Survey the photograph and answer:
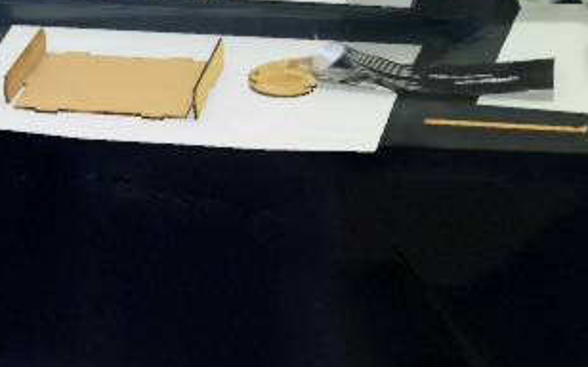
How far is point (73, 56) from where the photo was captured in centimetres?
231.0

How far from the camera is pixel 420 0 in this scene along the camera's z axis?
2.311 meters

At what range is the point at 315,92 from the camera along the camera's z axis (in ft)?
7.391

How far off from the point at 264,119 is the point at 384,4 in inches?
5.67

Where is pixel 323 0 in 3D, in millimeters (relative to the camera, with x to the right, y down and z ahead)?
(21, -128, 2314)

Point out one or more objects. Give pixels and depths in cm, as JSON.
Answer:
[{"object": "black glue tube", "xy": [415, 79], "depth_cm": 225.5}, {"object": "tan wooden panel", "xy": [98, 79], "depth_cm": 227.6}, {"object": "white paper sheet", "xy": [346, 113], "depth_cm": 222.3}]

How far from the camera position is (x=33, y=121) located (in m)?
2.230

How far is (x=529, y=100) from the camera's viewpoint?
2.231m

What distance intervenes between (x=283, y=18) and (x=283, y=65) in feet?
0.166

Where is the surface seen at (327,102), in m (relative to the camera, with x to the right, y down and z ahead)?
(0.023, -0.055, 2.239)

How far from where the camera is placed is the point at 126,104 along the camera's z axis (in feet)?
7.353

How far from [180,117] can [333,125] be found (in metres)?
0.104

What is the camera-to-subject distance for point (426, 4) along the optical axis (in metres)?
2.318

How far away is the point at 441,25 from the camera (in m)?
2.305

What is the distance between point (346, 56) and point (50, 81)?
0.205m
